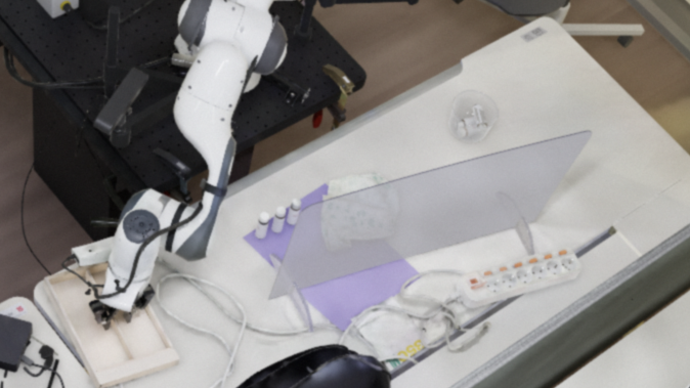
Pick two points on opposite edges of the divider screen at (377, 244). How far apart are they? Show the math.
True size: about 70.7 cm
Edges: (275, 280), (562, 180)
Apparent size = sqrt((562 - 275)^2 + (280 - 180)^2) = 304 px
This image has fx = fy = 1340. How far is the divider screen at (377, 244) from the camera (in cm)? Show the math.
Distance from the camera = focal length * true size / apparent size = 1340 * 70.7 / 304 = 311.6 cm
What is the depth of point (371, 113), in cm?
330.9
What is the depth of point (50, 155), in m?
3.692
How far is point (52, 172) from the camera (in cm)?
374.8
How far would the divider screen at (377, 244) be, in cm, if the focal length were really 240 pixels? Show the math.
Distance from the camera = focal length * true size / apparent size = 240 * 70.7 / 304 = 55.8 cm
